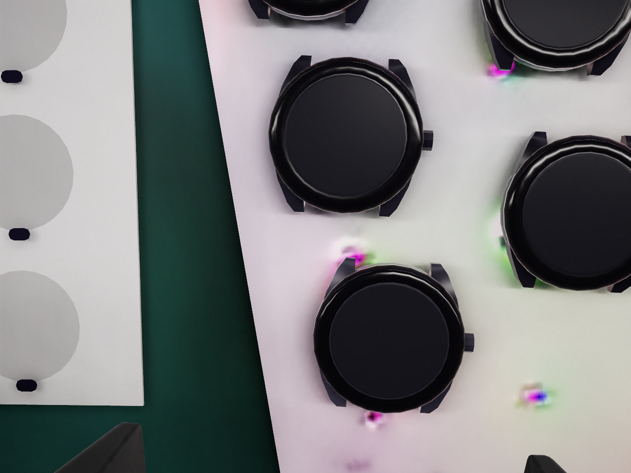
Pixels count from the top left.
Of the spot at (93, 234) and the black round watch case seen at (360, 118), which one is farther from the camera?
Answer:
the spot at (93, 234)
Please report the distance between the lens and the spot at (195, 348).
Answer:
21.6 cm
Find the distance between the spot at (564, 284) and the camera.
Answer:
18.2 cm
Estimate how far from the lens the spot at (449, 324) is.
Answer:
18.5 cm
